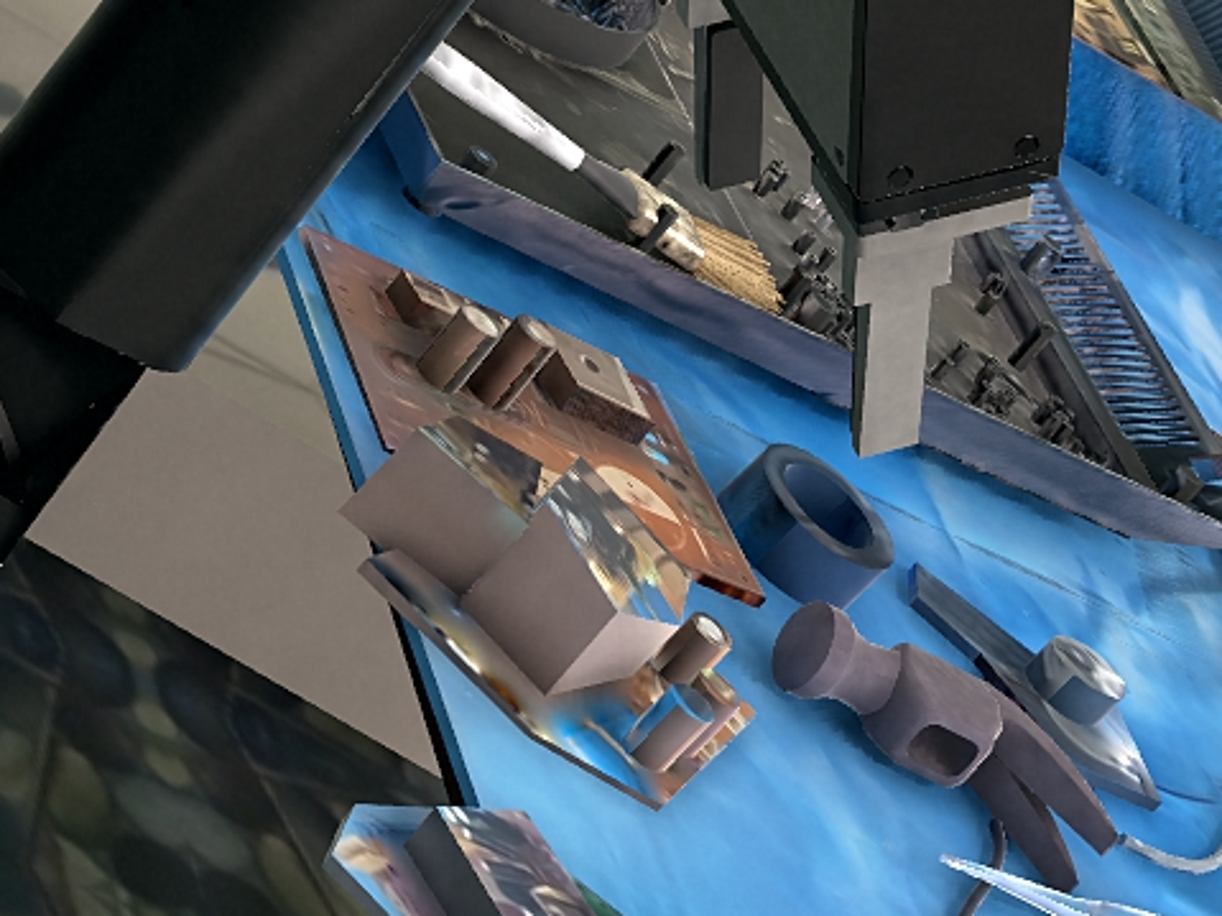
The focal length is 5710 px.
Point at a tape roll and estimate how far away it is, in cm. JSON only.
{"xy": [794, 537], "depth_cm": 162.6}
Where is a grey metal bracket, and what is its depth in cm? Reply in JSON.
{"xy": [1105, 753], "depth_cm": 168.8}
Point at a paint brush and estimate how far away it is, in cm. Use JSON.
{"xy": [710, 243], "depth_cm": 173.1}
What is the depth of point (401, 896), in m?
1.330
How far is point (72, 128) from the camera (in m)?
1.020
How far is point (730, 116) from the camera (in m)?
1.239
